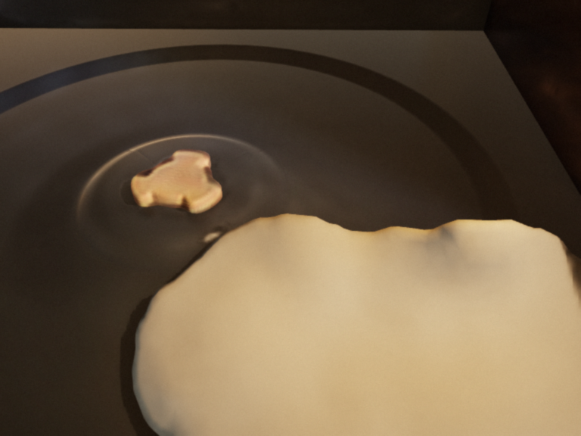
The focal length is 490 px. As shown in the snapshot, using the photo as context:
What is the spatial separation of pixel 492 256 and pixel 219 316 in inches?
3.45

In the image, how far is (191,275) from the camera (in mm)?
175

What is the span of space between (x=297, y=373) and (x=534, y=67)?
8.37 inches

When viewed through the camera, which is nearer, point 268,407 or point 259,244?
point 268,407

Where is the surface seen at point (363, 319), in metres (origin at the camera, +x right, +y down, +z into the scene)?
(0.023, 0.032, 0.156)

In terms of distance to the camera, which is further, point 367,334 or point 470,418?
point 367,334

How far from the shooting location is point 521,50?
0.901 feet

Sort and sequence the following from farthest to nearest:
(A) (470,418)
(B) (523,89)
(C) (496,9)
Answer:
(C) (496,9) → (B) (523,89) → (A) (470,418)

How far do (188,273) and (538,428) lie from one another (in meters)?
0.118

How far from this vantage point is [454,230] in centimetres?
15.0

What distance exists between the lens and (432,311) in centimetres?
15.2

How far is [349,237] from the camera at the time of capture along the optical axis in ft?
0.561

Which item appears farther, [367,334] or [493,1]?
[493,1]

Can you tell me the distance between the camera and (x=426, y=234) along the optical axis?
157mm

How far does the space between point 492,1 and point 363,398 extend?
11.36 inches

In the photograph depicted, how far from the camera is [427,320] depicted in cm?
15.1

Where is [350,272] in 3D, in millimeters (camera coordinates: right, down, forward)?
(20, 18, 163)

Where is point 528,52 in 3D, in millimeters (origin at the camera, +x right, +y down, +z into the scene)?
(130, -90, 266)

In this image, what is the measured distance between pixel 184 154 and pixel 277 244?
78mm

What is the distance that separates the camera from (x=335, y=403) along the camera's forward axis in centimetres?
13.7

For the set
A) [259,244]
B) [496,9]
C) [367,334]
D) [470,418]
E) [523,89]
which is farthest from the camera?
[496,9]

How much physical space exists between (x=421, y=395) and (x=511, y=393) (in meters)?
0.025

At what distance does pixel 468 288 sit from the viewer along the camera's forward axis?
152 millimetres
